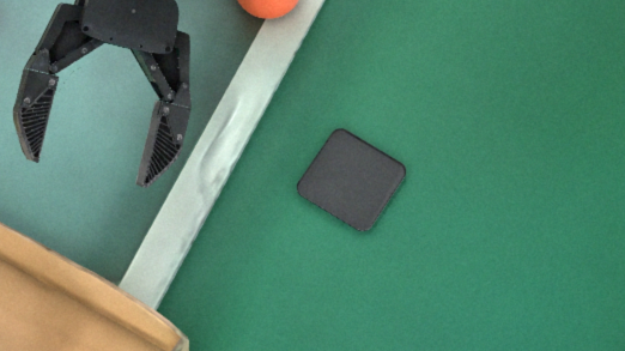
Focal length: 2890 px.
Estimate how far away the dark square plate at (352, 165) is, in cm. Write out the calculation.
Actual size: about 7.4 cm
Edges: (316, 155), (386, 202)
Size in pixels = sqrt((386 - 316)^2 + (202 - 155)^2) = 84 px
Distance = focal length * actual size / size in pixels = 2890 * 7.4 / 84 = 254.6 cm
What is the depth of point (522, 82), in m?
2.551
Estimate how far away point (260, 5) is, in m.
2.527
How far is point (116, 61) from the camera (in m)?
2.528
